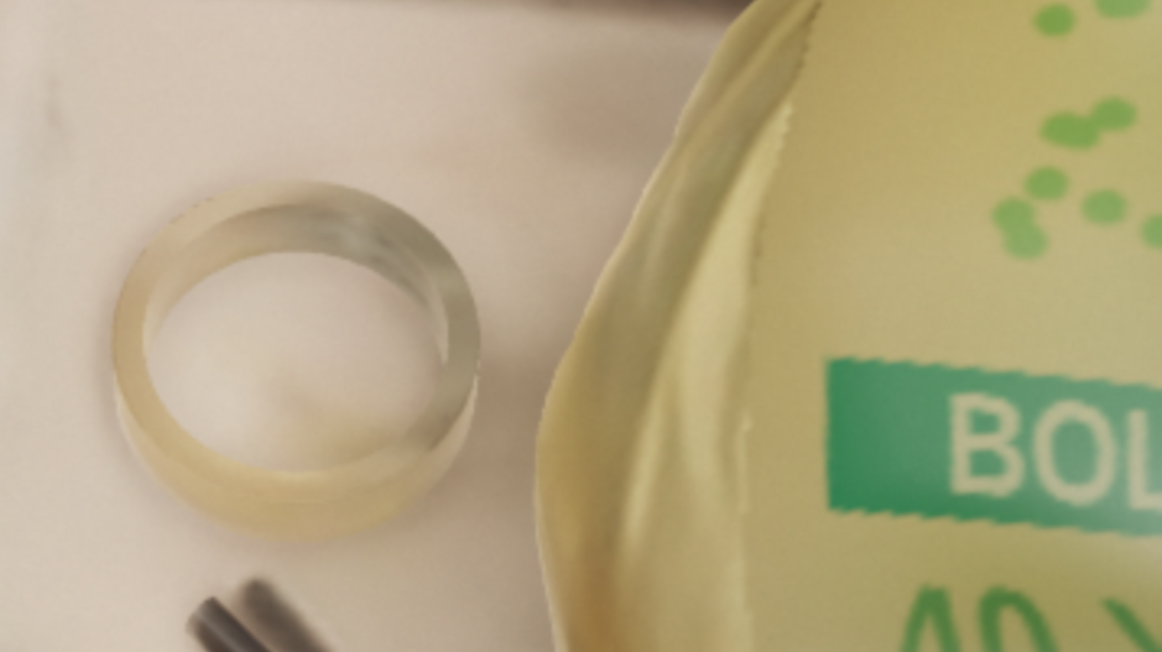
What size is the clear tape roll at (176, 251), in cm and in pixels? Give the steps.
True size ~ 9.1 cm
Opposite edges: (114, 360), (479, 360)
Size in pixels = 479 - 114 = 365 px
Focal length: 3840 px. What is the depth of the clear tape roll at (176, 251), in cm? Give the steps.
Distance from the camera = focal length * true size / size in pixels = 3840 * 9.1 / 365 = 95.7 cm
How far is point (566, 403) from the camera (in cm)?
84.5
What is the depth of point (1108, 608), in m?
0.77
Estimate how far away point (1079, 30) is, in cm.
80.1
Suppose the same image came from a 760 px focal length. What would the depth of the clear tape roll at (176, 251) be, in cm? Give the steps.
Distance from the camera = focal length * true size / size in pixels = 760 * 9.1 / 365 = 18.9 cm
